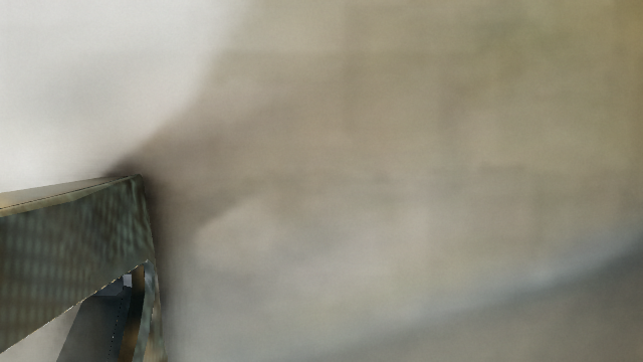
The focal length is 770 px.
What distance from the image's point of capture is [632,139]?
96 millimetres

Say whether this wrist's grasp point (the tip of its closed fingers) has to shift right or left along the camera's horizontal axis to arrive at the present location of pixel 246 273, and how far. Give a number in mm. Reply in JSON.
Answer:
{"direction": "left", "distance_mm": 23}

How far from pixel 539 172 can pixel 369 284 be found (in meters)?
0.025

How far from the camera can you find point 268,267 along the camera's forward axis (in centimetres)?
9.2

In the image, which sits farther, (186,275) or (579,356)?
(579,356)

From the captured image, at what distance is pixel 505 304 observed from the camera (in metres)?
0.102

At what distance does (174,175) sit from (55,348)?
0.085 ft

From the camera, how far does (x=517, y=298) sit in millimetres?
102

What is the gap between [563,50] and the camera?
88 mm

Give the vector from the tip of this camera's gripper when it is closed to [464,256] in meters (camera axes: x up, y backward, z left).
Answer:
(-0.004, -0.008, -0.004)

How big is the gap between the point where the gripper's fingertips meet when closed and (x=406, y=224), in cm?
0.6

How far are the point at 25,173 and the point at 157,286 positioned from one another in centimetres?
1.8

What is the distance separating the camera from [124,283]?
0.270 ft

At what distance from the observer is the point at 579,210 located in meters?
0.099

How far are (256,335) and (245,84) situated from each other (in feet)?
0.107

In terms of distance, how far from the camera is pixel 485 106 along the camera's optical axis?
89mm

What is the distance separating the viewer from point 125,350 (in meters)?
0.079

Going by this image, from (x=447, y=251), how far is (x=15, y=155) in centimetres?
5.2

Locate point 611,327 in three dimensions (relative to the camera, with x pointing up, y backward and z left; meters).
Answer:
(-0.021, -0.109, -0.041)

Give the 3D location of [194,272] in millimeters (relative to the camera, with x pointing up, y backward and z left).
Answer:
(-11, -90, 15)

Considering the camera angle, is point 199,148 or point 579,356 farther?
point 579,356

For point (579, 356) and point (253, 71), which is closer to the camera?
point (253, 71)

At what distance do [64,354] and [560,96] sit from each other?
6.2cm

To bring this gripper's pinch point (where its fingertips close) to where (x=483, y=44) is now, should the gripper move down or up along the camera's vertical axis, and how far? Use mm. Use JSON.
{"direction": "up", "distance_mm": 20}

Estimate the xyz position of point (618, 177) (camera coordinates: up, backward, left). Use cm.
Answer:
(0.0, -9.8, -3.8)
